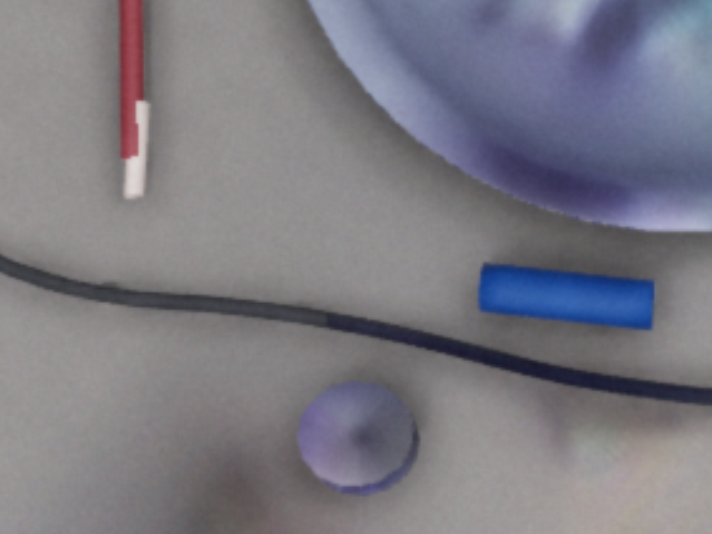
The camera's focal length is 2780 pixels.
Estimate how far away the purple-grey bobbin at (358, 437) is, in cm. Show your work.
True span ≈ 2.5 cm
Endpoints: (317, 396), (401, 481)
Apparent span = sqrt((401 - 317)^2 + (481 - 396)^2) = 120 px
Distance from the camera = focal length * true span / apparent span = 2780 * 2.5 / 120 = 57.9 cm
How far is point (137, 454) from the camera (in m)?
0.583
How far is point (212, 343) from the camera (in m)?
0.590
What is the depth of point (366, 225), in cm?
59.6
